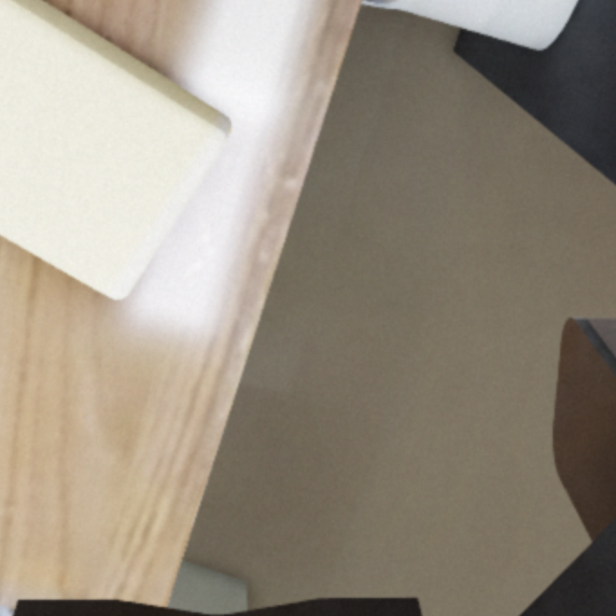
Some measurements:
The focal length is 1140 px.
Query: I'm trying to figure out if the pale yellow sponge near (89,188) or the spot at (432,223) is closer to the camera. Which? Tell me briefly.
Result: the pale yellow sponge near (89,188)
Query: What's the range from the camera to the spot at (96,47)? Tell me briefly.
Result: I'd estimate 14.7in.
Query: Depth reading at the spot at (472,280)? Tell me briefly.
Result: 53.5in from the camera.
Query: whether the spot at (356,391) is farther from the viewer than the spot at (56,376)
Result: Yes.
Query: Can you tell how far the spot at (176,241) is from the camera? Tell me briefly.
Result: 16.2in, roughly.
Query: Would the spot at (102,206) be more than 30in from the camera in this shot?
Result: No.
